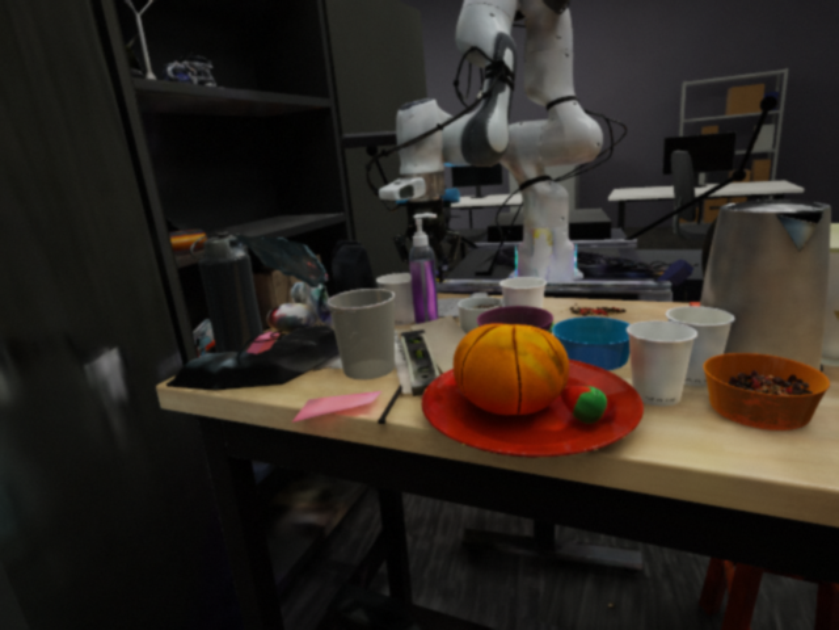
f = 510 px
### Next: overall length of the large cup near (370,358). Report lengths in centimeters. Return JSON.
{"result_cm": 14.3}

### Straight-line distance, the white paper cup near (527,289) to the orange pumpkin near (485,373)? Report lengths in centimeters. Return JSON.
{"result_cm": 31.2}

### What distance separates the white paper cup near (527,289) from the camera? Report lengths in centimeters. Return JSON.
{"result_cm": 84.1}

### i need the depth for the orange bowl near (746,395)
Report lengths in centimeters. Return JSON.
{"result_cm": 54.3}

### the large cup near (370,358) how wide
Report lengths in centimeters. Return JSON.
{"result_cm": 8.7}

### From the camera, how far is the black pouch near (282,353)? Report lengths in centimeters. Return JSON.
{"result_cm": 80.3}

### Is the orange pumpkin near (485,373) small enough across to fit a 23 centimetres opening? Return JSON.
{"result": true}

